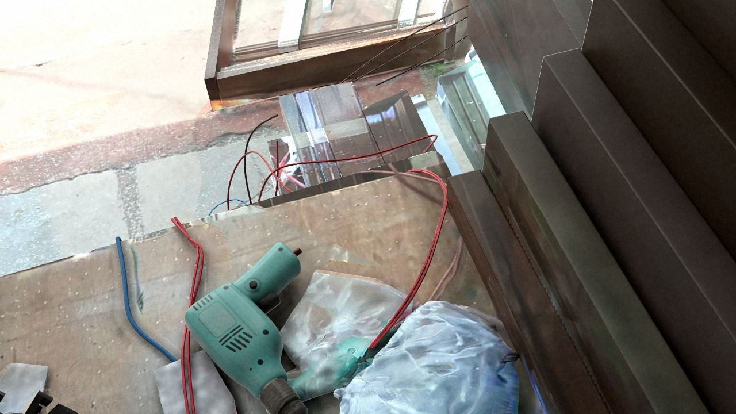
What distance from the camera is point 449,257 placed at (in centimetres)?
92.8

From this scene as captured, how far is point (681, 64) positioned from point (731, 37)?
44 millimetres

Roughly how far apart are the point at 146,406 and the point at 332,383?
200 mm

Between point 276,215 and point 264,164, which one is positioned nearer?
point 276,215

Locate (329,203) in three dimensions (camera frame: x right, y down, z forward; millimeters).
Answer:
(-49, -4, 986)

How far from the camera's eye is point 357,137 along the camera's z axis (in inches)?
49.56

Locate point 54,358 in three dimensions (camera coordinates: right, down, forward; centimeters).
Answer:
(-35.0, 16.9, 86.3)

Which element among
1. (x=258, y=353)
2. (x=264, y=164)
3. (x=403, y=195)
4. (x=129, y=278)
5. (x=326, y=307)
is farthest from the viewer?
(x=264, y=164)

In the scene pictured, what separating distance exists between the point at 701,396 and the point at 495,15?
778 mm

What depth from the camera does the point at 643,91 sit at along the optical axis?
72.7 centimetres

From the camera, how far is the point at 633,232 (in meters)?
0.722

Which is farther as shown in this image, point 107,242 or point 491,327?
point 107,242

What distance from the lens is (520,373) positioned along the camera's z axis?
2.732 feet

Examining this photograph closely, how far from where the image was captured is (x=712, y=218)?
67.2 cm

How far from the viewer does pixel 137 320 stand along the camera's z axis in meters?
0.890

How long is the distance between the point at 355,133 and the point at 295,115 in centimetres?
11.2

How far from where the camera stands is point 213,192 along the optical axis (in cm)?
246.5
